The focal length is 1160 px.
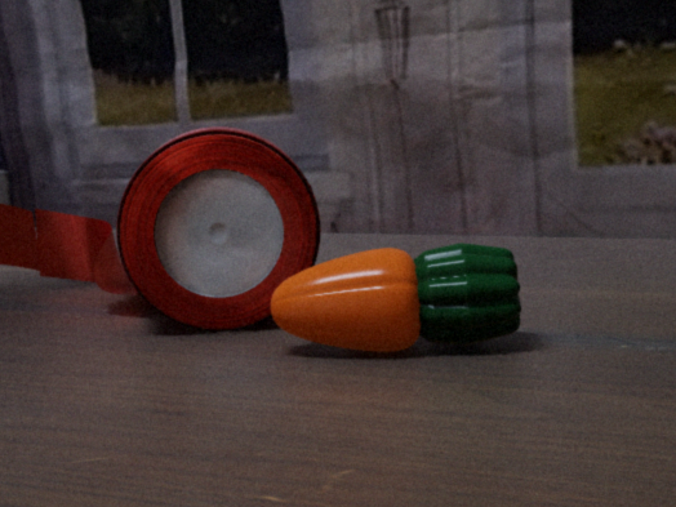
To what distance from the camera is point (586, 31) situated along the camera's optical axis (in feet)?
2.269

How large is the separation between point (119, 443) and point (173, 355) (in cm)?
11.0

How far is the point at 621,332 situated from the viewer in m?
0.458

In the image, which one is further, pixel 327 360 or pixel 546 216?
pixel 546 216

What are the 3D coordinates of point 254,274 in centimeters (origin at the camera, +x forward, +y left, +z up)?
(48.4, 3.5, -0.9)

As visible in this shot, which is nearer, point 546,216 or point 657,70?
point 657,70

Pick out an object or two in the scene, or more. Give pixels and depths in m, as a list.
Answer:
- toy carrot (337, 294): 0.426 m
- red orange ribbon (190, 235): 0.479 m

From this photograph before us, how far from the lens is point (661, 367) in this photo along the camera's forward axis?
40.3 centimetres

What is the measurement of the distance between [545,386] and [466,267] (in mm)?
61

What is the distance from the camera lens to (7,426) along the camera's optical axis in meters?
0.362

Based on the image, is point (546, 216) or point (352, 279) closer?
point (352, 279)

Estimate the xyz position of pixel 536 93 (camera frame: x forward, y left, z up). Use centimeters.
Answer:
(70.9, -12.0, 9.8)

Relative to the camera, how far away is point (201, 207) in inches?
18.82

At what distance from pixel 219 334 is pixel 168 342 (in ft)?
0.075

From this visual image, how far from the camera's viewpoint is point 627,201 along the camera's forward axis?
70.1 centimetres

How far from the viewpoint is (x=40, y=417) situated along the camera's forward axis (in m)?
0.371

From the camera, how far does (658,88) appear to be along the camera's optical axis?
2.229 ft
